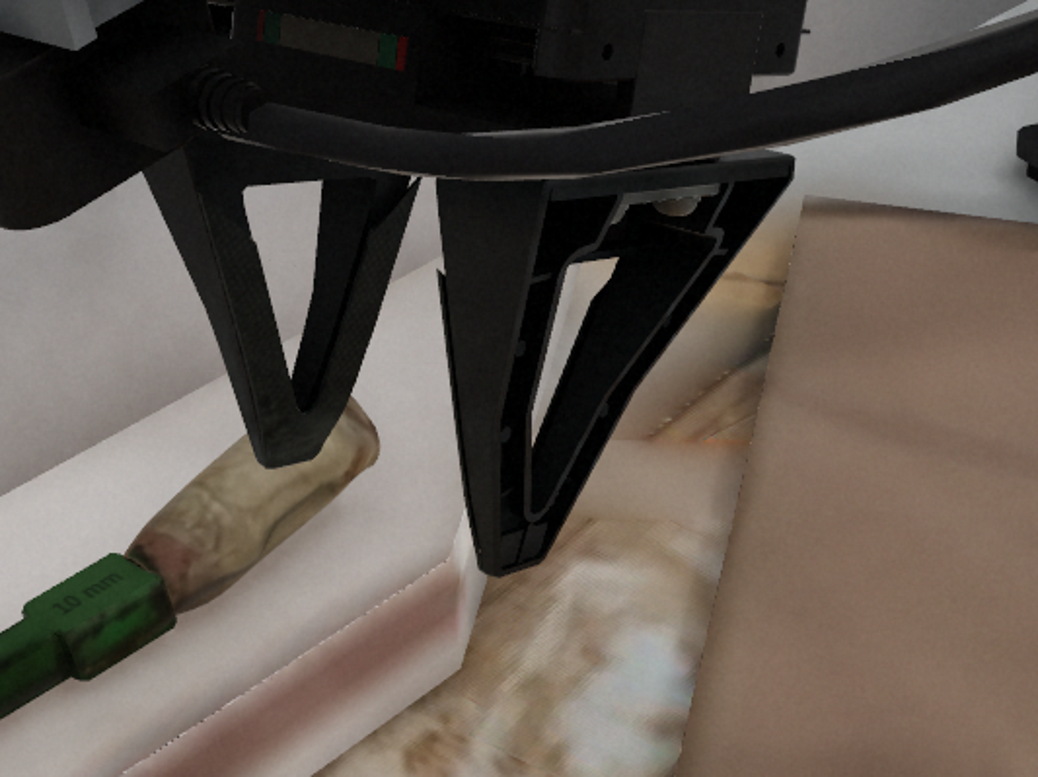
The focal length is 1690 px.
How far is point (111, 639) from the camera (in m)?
0.421
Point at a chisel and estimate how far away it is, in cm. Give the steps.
Position in the image: (119, 624)
Endpoints: (61, 582), (119, 662)
Span in pixels = √((119 − 61)² + (662 − 582)²) = 99 px
True span ≈ 2.5 cm
Depth = focal length × true span ÷ span in pixels = 1690 × 2.5 ÷ 99 = 42.7 cm
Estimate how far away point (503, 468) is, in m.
0.286
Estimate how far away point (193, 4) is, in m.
0.237
